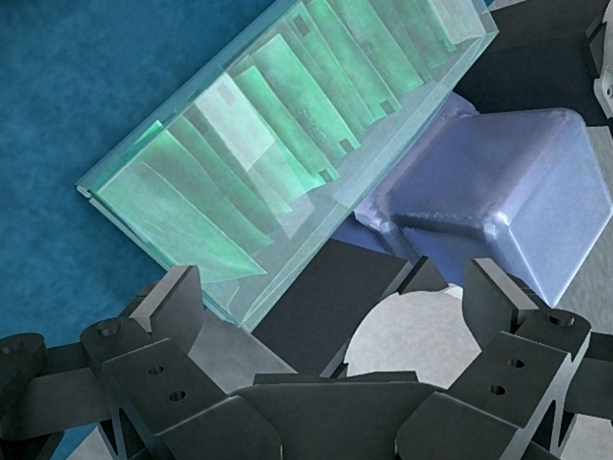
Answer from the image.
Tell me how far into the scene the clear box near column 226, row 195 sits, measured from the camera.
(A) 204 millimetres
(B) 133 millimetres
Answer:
(A)
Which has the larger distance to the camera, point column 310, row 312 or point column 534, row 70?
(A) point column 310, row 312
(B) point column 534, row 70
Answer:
(B)
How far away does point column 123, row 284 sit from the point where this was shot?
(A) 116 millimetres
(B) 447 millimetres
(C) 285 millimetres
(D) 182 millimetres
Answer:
(C)
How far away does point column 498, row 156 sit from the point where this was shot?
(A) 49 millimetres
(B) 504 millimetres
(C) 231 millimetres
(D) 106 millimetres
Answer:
(B)
